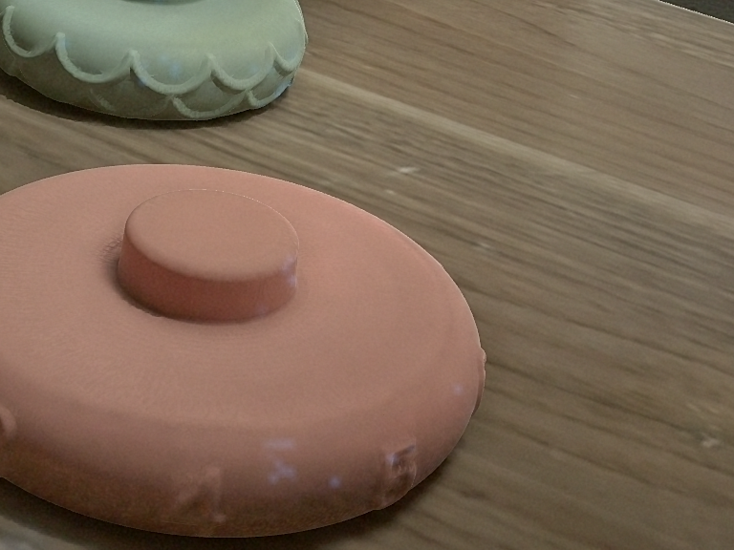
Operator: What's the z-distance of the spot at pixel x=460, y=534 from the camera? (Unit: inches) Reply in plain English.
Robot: The camera is 9.7 in from the spot at pixel x=460, y=534.
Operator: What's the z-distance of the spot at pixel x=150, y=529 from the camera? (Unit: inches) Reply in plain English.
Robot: The camera is 9.2 in from the spot at pixel x=150, y=529.
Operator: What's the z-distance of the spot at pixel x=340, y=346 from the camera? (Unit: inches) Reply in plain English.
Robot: The camera is 9.9 in from the spot at pixel x=340, y=346.
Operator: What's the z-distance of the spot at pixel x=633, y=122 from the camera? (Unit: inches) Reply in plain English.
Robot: The camera is 15.0 in from the spot at pixel x=633, y=122.
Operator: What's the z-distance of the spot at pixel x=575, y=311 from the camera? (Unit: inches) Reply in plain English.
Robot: The camera is 12.1 in from the spot at pixel x=575, y=311.
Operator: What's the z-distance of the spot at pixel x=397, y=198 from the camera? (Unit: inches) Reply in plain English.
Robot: The camera is 13.1 in from the spot at pixel x=397, y=198.
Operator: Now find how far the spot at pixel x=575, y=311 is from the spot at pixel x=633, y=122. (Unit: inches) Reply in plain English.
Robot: My estimate is 3.4 in.
